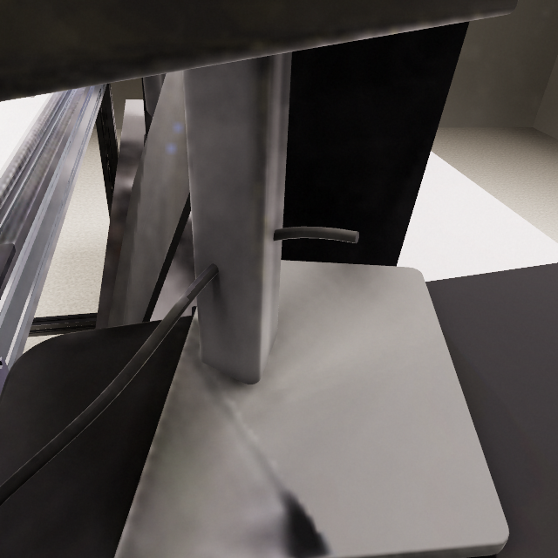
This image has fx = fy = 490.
| the spot at x=261, y=297 z-depth | 23.6 centimeters |
| the spot at x=20, y=124 z-depth | 61.9 centimeters |
| the spot at x=168, y=227 depth | 36.0 centimeters |
| more remote of the spot at x=176, y=183 and the spot at x=288, y=193 | the spot at x=288, y=193 |
| lens-to-spot at x=503, y=389 distance | 29.5 centimeters |
| the spot at x=462, y=488 depth from viewpoint | 22.0 centimeters |
